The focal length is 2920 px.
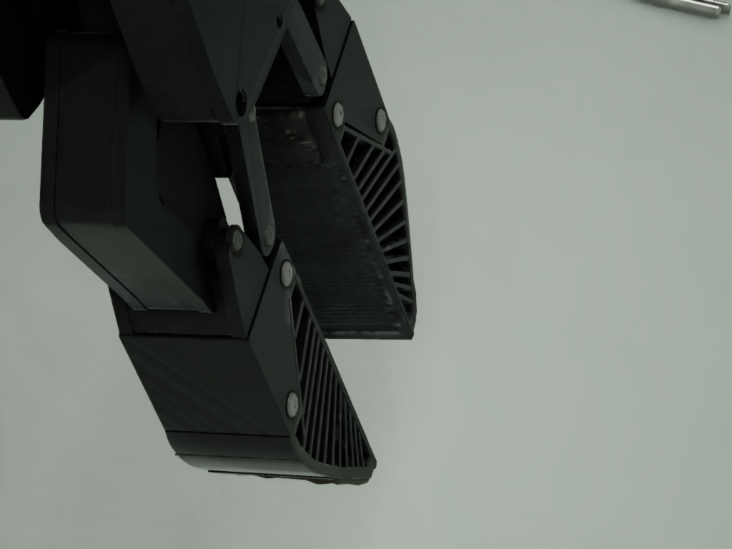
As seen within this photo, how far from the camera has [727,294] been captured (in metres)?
0.725

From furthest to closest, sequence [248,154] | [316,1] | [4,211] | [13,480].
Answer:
[4,211] → [13,480] → [316,1] → [248,154]

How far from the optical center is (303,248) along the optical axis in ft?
1.909

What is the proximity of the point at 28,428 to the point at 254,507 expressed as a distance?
5.7cm

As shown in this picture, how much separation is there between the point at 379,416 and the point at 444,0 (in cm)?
13.5

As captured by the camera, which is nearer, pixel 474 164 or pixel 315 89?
pixel 315 89

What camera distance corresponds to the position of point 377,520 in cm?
68.0

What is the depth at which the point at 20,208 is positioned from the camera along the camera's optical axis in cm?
72.8

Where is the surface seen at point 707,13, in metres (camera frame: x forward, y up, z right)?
(0.779, 0.070, 0.091)

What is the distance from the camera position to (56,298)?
2.335 ft

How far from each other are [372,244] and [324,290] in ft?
0.067

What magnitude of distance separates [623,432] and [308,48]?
0.194 m

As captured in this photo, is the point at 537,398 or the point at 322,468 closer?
the point at 322,468

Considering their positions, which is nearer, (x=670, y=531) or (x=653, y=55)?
(x=670, y=531)

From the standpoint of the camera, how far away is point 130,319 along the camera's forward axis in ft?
1.709

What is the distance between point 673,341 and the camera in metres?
0.716

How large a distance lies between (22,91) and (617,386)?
0.848 ft

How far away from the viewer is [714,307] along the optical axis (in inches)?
28.44

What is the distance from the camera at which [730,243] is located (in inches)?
28.93

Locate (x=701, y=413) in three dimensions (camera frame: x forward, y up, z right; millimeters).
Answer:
(703, -34, 81)

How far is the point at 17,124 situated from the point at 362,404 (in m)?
0.121

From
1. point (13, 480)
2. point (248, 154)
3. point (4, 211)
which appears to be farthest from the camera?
point (4, 211)

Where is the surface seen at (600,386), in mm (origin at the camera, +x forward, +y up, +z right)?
(706, -27, 57)
